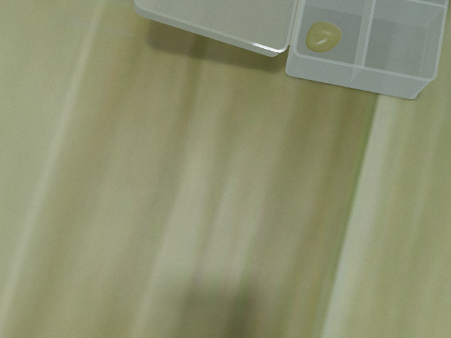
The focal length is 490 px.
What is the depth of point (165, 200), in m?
0.222
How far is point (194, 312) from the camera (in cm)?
21.6
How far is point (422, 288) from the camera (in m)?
0.216
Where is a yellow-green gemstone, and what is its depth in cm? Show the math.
Pixel: (320, 37)
Edge pixels: (315, 52), (330, 22)
Apparent size = √((330 - 315)² + (52 - 22)²) = 34 px
Real size ≈ 1.5 cm
Depth = focal length · real size / apparent size = 490 · 1.5 / 34 = 21.6 cm
